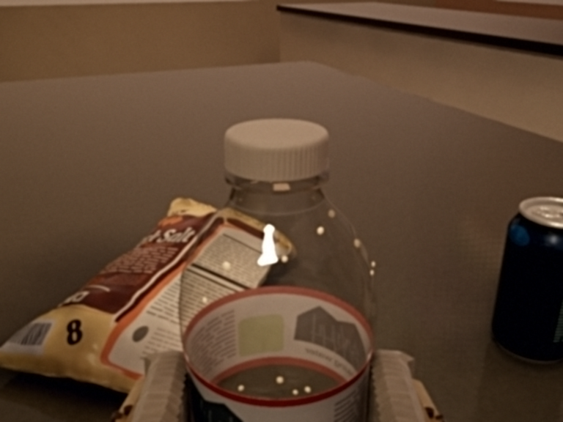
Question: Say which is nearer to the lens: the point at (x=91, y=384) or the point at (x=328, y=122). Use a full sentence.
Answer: Depth-wise, of the point at (x=91, y=384) and the point at (x=328, y=122), the nearer is the point at (x=91, y=384).

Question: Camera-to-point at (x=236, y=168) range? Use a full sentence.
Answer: Along the camera's viewing axis, the point at (x=236, y=168) is 15.5 centimeters out.

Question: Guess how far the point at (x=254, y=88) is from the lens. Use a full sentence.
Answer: From the lens, the point at (x=254, y=88) is about 148.2 centimeters away.

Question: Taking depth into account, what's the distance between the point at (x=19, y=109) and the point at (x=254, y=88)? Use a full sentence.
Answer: The distance of the point at (x=19, y=109) from the point at (x=254, y=88) is about 56.0 centimeters.

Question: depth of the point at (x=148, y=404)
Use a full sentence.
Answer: In camera coordinates, the point at (x=148, y=404) has a depth of 14.9 centimeters.

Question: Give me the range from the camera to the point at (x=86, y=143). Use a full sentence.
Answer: The camera depth at the point at (x=86, y=143) is 101.7 centimeters.

